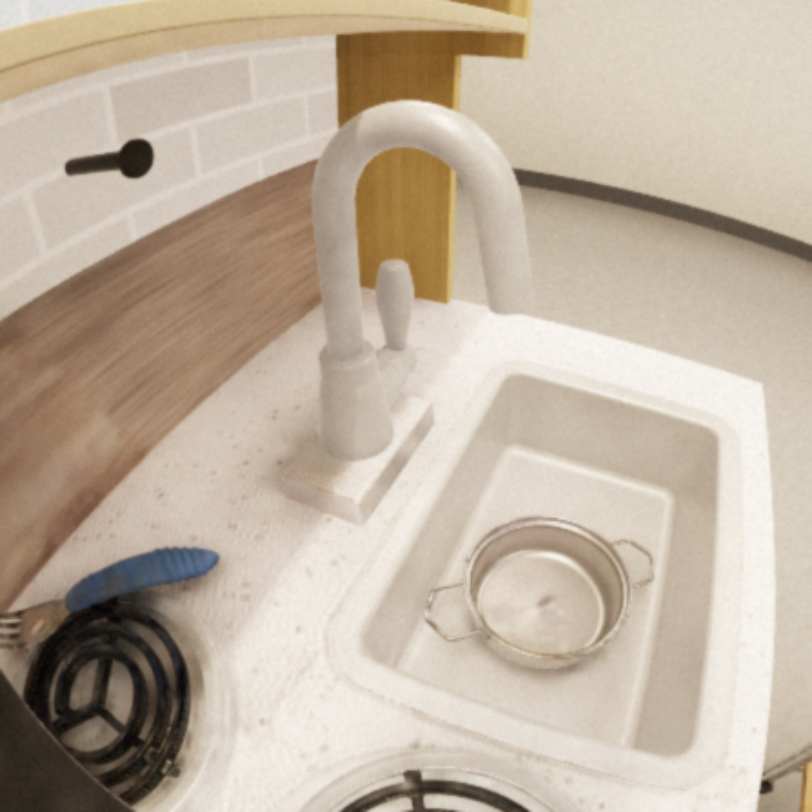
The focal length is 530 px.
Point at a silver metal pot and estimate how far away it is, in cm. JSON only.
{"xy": [524, 565], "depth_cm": 34.1}
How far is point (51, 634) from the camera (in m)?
0.189
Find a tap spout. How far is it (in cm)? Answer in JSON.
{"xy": [498, 231], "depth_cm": 18.1}
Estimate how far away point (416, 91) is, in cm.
32.9
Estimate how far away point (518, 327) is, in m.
0.427
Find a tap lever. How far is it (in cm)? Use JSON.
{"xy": [393, 289], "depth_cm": 27.7}
